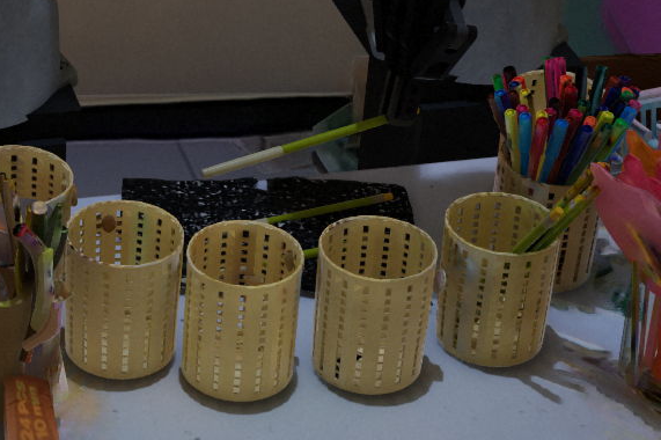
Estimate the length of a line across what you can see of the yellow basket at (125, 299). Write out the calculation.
Real size: about 12.8 cm
Opposite edges: (111, 378), (127, 200)
Apparent size = sqrt((127 - 111)^2 + (378 - 200)^2) = 179 px
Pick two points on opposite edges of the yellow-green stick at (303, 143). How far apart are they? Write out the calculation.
Real size: about 14.9 cm
Opposite edges: (201, 174), (386, 119)
Apparent size = sqrt((386 - 201)^2 + (174 - 119)^2) = 193 px
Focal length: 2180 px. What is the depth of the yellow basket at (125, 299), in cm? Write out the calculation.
Distance from the camera = focal length * real size / apparent size = 2180 * 12.8 / 179 = 155.9 cm
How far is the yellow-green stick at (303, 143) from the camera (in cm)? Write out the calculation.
Distance from the camera = focal length * real size / apparent size = 2180 * 14.9 / 193 = 168.3 cm
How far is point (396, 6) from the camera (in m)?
1.61
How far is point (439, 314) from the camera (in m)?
1.60
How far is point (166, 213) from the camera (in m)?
1.56
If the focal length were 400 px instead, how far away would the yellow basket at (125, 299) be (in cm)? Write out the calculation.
Distance from the camera = focal length * real size / apparent size = 400 * 12.8 / 179 = 28.6 cm
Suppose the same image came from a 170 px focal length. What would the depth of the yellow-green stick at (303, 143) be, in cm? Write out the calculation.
Distance from the camera = focal length * real size / apparent size = 170 * 14.9 / 193 = 13.1 cm
